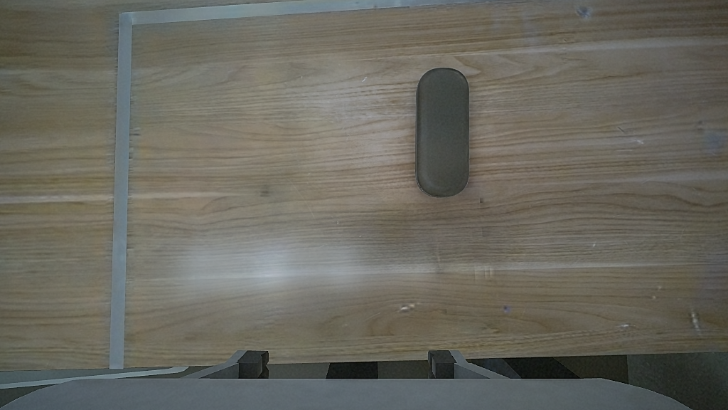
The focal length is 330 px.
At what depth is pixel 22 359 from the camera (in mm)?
419

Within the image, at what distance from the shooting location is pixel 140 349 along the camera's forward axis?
0.417m

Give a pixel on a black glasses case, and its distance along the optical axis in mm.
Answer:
(439, 164), 388 mm

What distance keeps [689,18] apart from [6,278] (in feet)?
3.132

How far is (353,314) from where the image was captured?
1.359ft

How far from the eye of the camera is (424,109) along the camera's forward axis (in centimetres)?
39.3

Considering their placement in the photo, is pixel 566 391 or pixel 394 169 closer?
pixel 566 391

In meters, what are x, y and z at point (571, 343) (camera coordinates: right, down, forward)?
(0.258, 0.172, 0.407)

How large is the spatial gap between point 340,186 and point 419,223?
0.111 meters

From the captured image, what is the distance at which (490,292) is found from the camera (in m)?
0.412

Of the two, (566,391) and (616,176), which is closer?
(566,391)

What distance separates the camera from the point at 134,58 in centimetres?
43.9

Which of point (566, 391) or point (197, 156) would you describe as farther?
point (197, 156)

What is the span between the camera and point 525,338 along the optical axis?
0.408 meters

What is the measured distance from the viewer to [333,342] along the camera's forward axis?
0.413 m

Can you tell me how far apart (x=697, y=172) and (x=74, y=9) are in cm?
84.9

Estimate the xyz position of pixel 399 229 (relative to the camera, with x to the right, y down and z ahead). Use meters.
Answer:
(0.046, 0.031, 0.419)

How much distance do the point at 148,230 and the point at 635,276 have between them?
62.5 centimetres
